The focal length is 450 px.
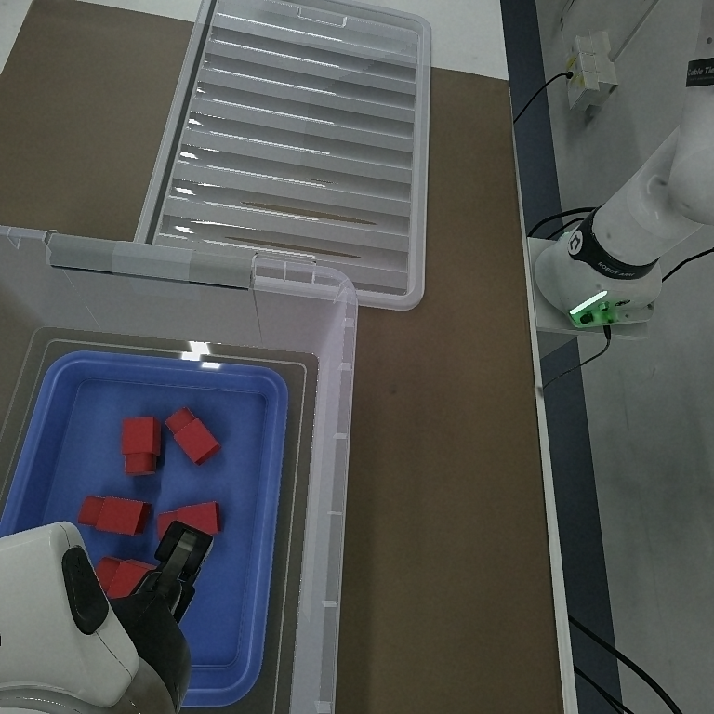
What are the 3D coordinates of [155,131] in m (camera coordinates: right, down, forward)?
(-0.296, -0.331, 0.666)

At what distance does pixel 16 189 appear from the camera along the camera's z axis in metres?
0.601

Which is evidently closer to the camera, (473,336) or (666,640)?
(473,336)

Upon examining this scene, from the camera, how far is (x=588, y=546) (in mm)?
1315

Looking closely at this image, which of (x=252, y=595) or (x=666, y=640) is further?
(x=666, y=640)

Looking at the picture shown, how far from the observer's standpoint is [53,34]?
69.7cm

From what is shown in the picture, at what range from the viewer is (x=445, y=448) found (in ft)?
1.882

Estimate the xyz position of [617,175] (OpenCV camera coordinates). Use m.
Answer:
(0.821, -0.572, 1.429)

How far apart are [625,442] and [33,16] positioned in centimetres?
158.1

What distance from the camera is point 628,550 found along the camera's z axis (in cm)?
122.3

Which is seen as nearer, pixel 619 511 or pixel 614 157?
pixel 619 511

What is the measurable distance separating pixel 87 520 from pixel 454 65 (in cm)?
89.3

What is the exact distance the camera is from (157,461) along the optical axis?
0.508m

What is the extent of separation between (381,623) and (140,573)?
0.257m

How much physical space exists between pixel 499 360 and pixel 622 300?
294 mm

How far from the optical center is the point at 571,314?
77.4 centimetres

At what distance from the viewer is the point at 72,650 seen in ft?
0.511
